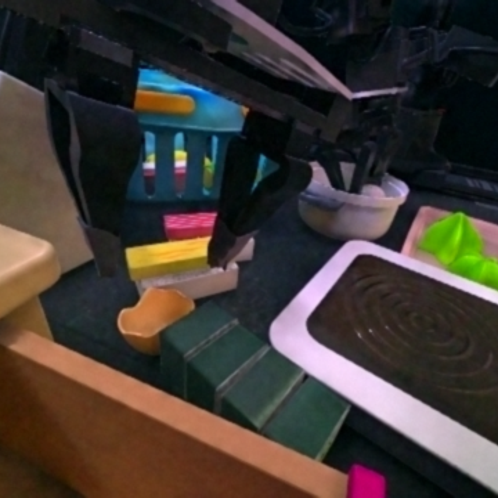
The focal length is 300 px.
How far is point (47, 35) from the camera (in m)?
0.170
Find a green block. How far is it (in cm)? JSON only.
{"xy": [204, 321], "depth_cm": 15.8}
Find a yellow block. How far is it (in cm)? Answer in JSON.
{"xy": [170, 260], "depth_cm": 20.4}
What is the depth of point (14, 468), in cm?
11.3
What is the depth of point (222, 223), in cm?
17.9
